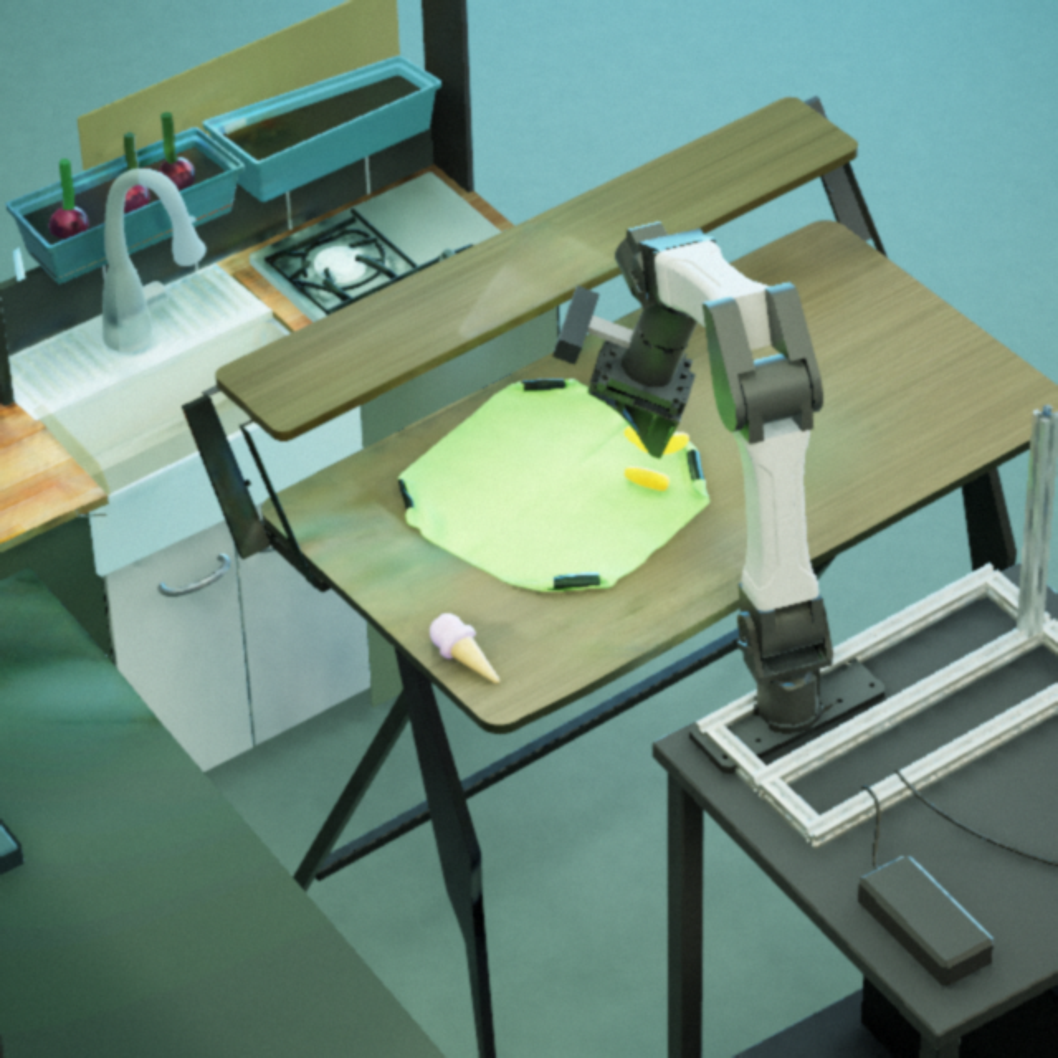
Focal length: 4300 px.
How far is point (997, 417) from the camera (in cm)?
459.4
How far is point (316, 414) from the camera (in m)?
4.43
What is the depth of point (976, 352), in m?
4.67
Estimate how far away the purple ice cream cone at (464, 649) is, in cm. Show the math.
Actual size ≈ 9.0 cm
Edges: (435, 620), (498, 682)
Apparent size = √((498 - 435)² + (682 - 620)²) = 88 px
Depth = focal length · actual size / apparent size = 4300 · 9.0 / 88 = 439.8 cm
